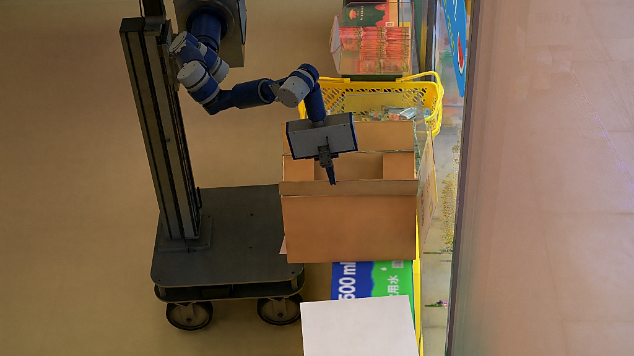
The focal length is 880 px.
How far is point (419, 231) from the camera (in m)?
2.355
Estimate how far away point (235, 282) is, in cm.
311.2
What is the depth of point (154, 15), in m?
2.658
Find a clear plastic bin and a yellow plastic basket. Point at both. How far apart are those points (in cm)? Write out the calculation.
Clear plastic bin: pixel (390, 62), depth ≈ 303.1 cm
Yellow plastic basket: pixel (434, 87), depth ≈ 308.5 cm
Gap across the image ≈ 17.7 cm
Depth gap = 308.5 − 303.1 = 5.4 cm
Total distance = √(gap across the image² + depth gap²) = √(17.7² + 5.4²) = 18.5 cm
